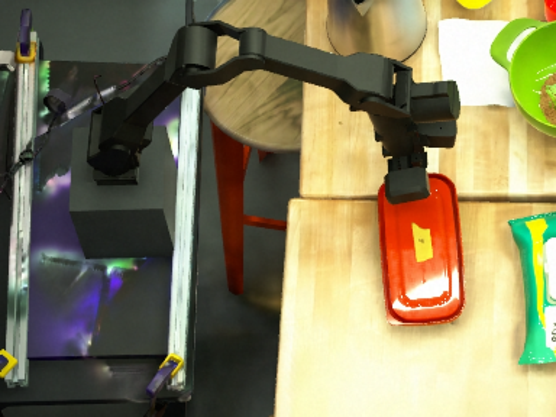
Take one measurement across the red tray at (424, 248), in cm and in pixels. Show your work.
Real span ≈ 11.7 cm
Opposite edges: (381, 252), (461, 246)
Apparent span = √((461 − 381)² + (252 − 246)²) = 80 px
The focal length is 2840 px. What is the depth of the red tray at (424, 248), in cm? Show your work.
Distance from the camera = focal length × real span / apparent span = 2840 × 11.7 / 80 = 415.4 cm
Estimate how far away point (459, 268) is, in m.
4.110
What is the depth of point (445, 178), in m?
4.170
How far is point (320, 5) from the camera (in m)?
4.346
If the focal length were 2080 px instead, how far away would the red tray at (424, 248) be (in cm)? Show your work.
Distance from the camera = focal length × real span / apparent span = 2080 × 11.7 / 80 = 304.2 cm
